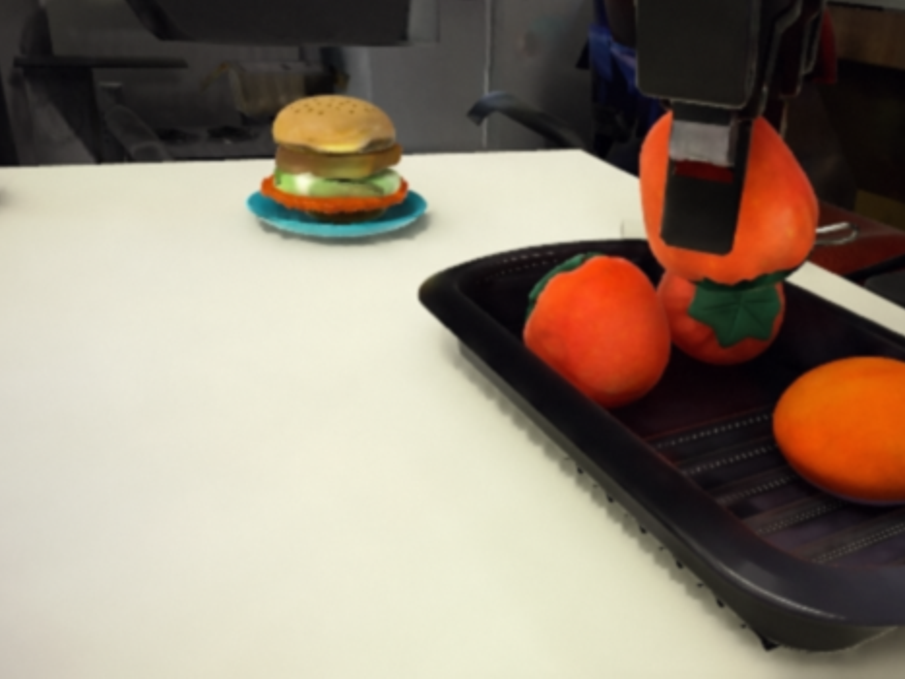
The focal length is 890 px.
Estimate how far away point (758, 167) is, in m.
0.247
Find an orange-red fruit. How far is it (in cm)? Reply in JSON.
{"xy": [785, 216], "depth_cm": 24.7}
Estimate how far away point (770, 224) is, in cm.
24.6
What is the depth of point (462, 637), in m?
0.215
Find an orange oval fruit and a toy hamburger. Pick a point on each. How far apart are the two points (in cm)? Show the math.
Orange oval fruit: pixel (888, 423), depth ≈ 25.7 cm
Toy hamburger: pixel (343, 165), depth ≈ 47.2 cm
Difference across the image ≈ 24.1 cm
Depth difference = 47.2 - 25.7 = 21.5 cm
Distance = √(difference across the image² + depth difference²) = √(24.1² + 21.5²) = 32.3 cm
